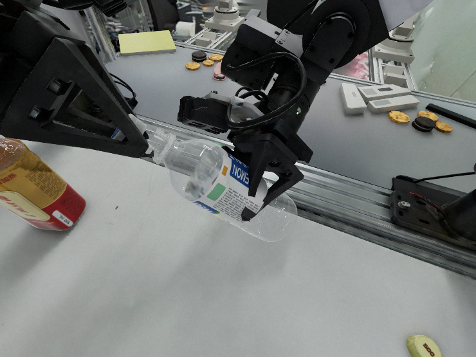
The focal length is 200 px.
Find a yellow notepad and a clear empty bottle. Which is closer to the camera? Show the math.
Yellow notepad: pixel (135, 44), depth ≈ 73.8 cm
Clear empty bottle: pixel (209, 164), depth ≈ 18.2 cm
Depths: 18.2 < 73.8
Closer: clear empty bottle
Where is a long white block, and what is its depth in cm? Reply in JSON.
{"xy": [408, 100], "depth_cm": 55.7}
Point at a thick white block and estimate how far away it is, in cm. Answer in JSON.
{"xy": [352, 101], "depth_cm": 53.8}
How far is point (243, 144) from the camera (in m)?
0.23
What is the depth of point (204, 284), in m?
0.29
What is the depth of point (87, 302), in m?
0.27
